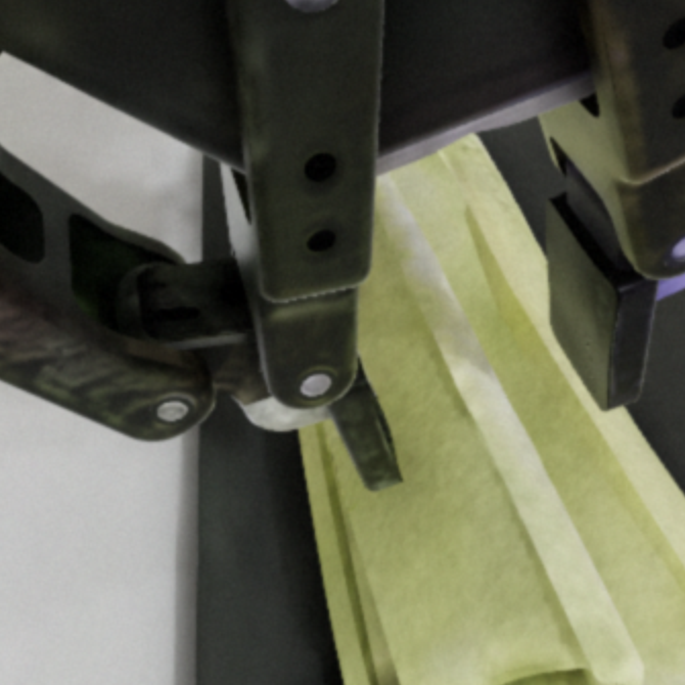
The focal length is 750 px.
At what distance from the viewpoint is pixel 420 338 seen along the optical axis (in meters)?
0.17

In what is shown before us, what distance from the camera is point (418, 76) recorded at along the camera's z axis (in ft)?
0.23

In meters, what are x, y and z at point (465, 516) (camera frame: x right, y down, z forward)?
(0.021, 0.031, 0.136)

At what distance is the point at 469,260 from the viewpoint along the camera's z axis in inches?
9.00

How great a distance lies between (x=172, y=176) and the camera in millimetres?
325

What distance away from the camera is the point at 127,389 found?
9.0 cm

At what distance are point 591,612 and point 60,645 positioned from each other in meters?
0.15

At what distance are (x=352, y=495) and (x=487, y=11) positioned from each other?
11.6cm

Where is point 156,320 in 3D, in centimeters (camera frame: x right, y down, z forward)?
(-2.5, -0.3, 9.7)

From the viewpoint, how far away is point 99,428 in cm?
24.9

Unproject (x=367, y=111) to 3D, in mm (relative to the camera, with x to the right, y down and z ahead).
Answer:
(2, -20, 65)

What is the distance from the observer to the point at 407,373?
165 mm

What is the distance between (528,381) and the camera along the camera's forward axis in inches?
7.99

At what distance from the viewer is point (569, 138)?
98mm
